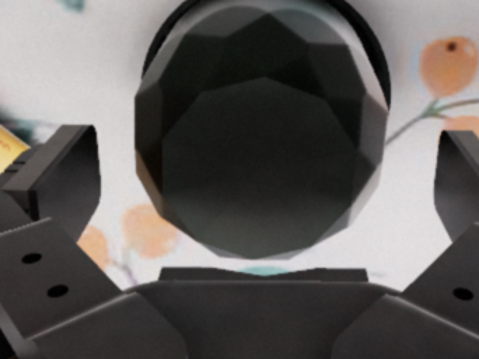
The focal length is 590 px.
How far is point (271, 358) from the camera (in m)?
0.07
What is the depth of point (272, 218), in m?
0.15
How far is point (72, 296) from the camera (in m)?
0.07
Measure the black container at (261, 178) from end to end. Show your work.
True span: about 8.0 cm
Endpoints: (187, 236), (339, 12)
Apparent span = sqrt((339 - 187)^2 + (236 - 12)^2) = 271 px
